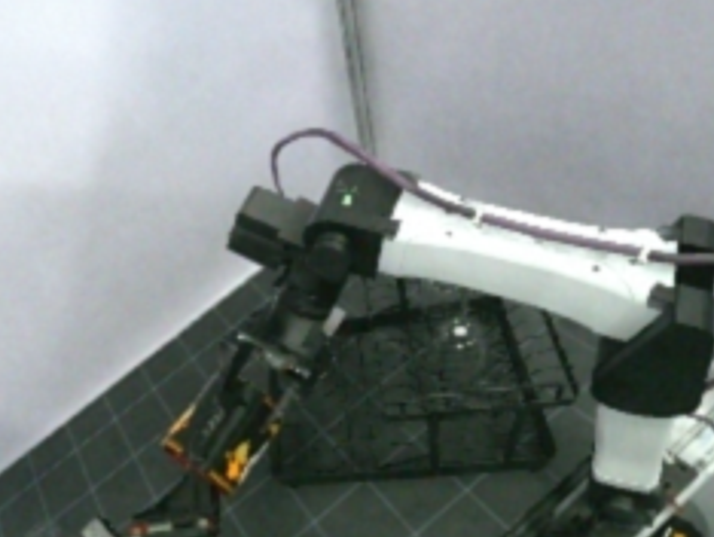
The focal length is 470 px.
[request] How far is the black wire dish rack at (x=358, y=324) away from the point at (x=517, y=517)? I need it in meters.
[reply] About 0.382 m.
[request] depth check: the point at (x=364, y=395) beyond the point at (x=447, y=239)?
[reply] Yes.
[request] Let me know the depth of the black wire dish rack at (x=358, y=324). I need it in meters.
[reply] About 0.875 m.
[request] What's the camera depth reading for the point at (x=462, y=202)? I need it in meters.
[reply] About 0.388 m.
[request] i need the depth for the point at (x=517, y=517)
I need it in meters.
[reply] About 0.697 m.
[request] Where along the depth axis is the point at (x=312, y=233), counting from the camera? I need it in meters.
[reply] About 0.386 m.
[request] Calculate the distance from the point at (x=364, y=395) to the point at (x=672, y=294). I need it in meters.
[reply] About 0.574 m.
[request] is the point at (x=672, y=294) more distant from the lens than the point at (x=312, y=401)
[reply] No.
